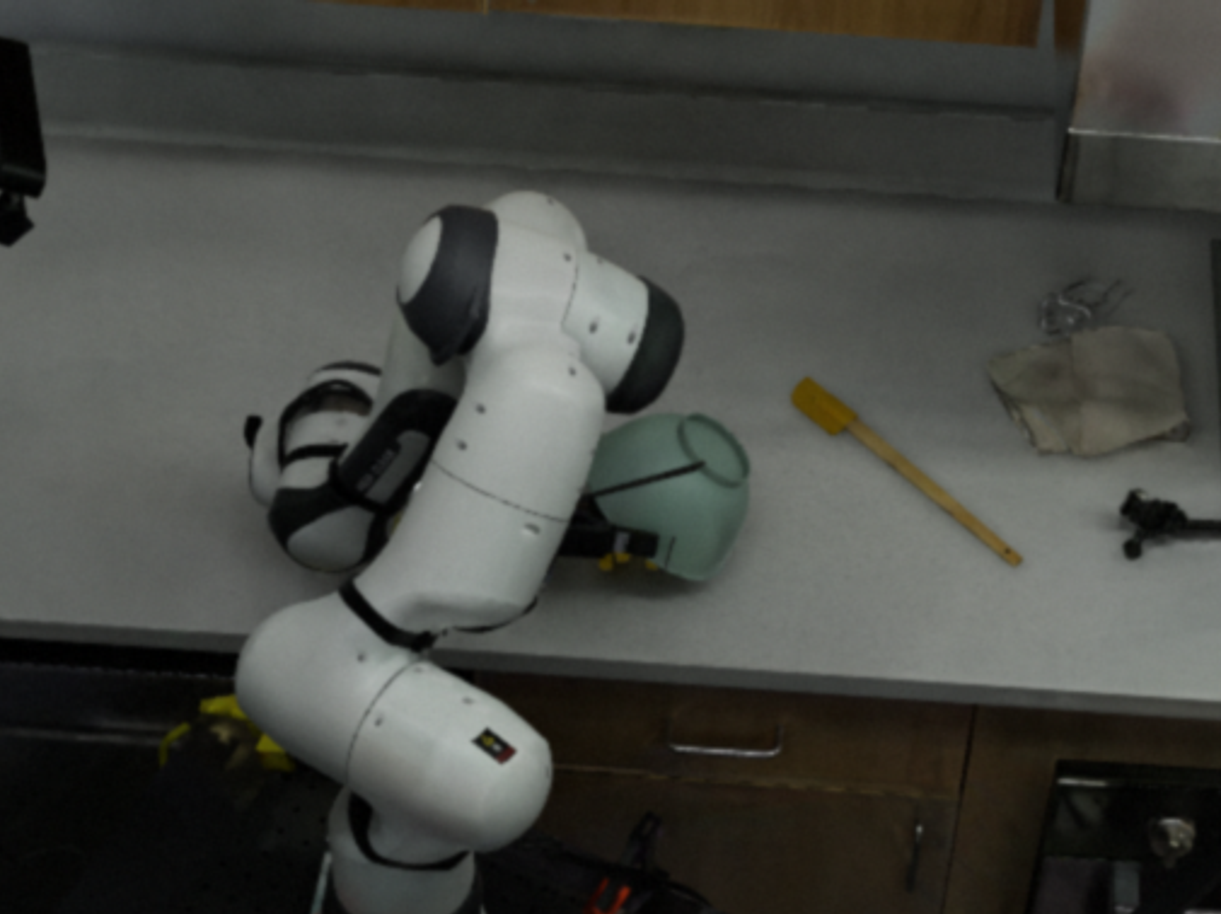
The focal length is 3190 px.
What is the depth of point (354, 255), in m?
3.123
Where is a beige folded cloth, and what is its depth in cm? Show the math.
Position in the image: (1118, 400)
Opposite edges: (1003, 408), (1182, 377)
Size in pixels = √((1182 - 1003)² + (408 - 377)²) = 182 px
True size ≈ 17.2 cm
Depth = focal length · true size / size in pixels = 3190 · 17.2 / 182 = 301.5 cm
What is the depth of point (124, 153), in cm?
319.6
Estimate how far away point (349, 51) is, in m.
3.138
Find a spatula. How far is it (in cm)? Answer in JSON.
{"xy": [830, 419], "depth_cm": 300.8}
